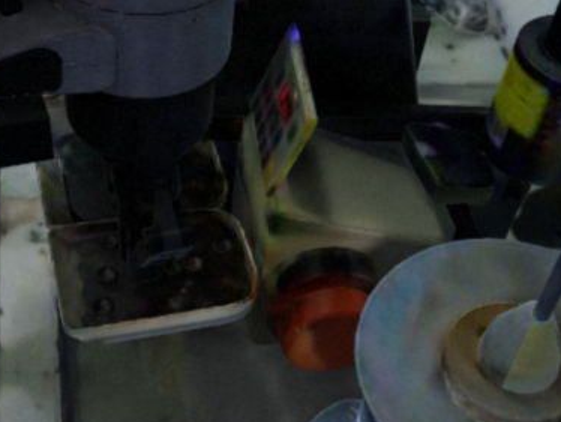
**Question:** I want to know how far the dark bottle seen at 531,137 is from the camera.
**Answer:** 58.2cm.

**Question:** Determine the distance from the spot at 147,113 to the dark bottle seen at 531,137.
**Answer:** 26.8cm.

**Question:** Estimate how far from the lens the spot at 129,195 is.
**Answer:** 50.0cm.

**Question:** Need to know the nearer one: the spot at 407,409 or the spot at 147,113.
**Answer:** The spot at 407,409.

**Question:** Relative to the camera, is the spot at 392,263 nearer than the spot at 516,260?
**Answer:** Nope.

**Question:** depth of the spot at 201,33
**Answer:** 40.7cm.

